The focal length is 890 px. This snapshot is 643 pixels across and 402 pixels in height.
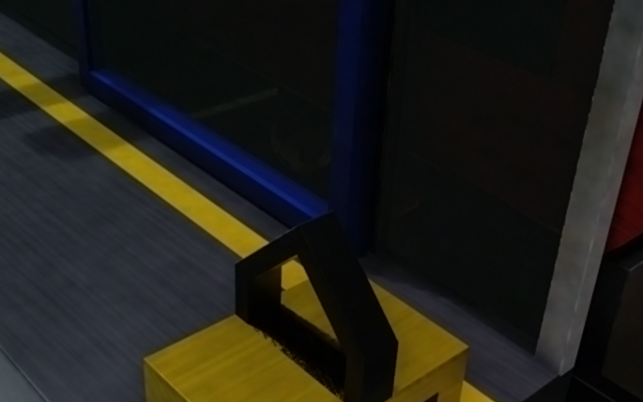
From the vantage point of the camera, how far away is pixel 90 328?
0.168 m

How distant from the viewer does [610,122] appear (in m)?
0.138

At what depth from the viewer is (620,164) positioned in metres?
0.142

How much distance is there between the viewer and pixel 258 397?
0.428 ft

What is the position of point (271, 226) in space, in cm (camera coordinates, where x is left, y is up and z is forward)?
(1.1, -0.6, 20.1)

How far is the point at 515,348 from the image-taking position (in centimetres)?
16.9

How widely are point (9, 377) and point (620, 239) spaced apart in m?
0.112

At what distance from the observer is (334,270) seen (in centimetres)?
12.5

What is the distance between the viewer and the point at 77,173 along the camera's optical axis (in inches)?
8.57

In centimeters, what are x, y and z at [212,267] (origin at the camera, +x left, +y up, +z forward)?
(2.3, -1.4, 18.7)

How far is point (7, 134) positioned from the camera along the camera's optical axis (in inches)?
9.17

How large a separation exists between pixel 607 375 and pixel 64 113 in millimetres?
155
